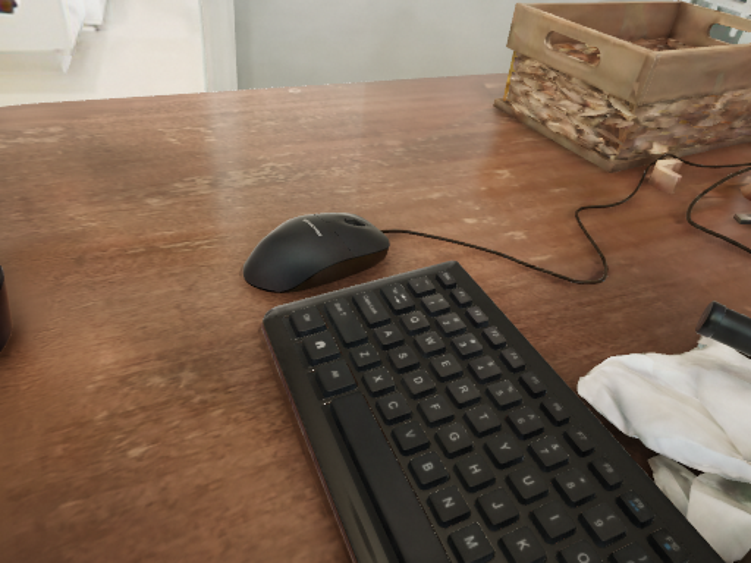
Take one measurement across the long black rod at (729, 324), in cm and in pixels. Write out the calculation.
Physical size ~ 2.0 cm
Edge pixels: (721, 344), (736, 310)
Size in the image = sqrt((736 - 721)**2 + (344 - 310)**2) = 37 px
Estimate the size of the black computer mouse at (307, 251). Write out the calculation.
Physical size ~ 10.2 cm
Edge pixels: (243, 270), (379, 231)
Size in the image = sqrt((379 - 243)**2 + (270 - 231)**2) = 141 px
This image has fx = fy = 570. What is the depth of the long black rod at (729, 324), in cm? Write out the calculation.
Depth = focal length * physical size / size in the image = 570 * 2.0 / 37 = 30.8 cm
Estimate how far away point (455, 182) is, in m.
0.532
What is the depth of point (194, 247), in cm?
40.9
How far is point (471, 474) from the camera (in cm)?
25.8
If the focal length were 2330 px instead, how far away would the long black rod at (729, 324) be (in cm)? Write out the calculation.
Depth = focal length * physical size / size in the image = 2330 * 2.0 / 37 = 125.9 cm
